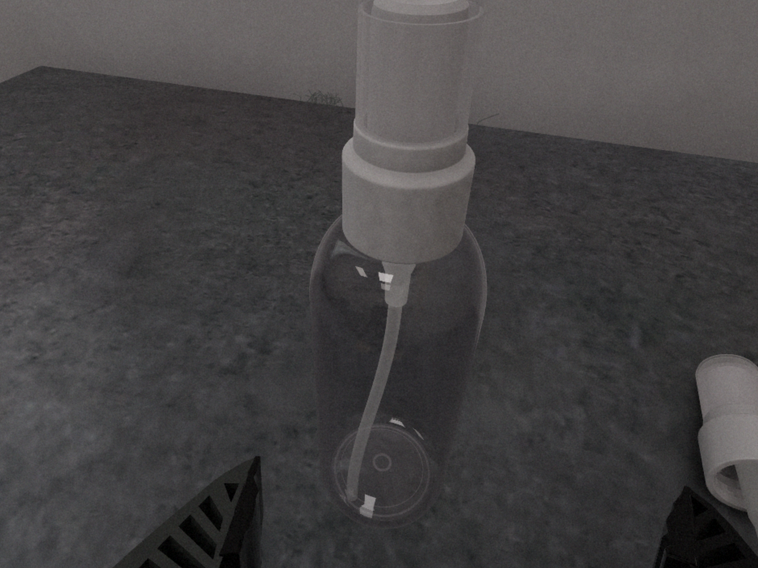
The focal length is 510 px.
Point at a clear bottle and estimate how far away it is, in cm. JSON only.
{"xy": [379, 443], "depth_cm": 11.3}
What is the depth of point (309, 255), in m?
0.24
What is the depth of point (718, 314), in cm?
20.9
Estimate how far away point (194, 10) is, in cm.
36.9
